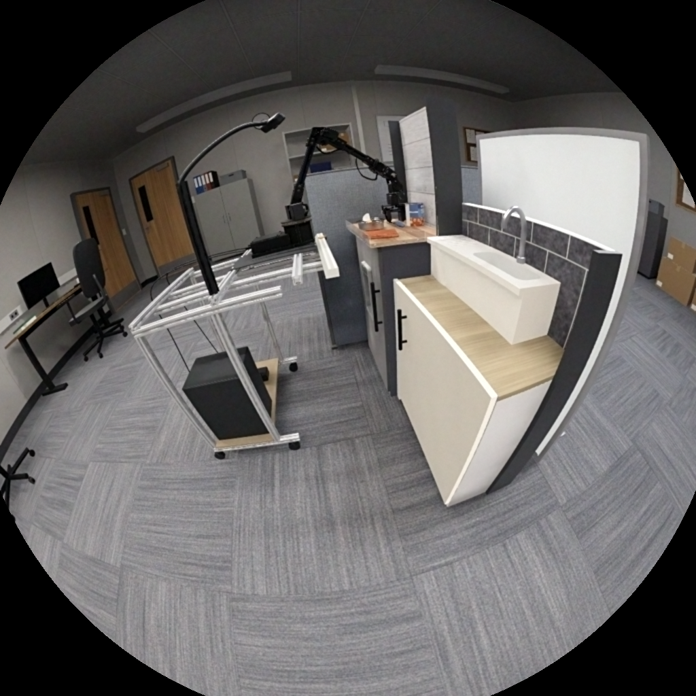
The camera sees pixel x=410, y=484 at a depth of seventy centimetres.
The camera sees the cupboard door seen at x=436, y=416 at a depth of fifty-nine centimetres.
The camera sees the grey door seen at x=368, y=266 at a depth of eighty-two centimetres.
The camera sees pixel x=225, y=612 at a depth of thirty-nine centimetres.
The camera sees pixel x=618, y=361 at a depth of eighty-six centimetres.
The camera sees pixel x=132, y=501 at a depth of sixty-six centimetres.
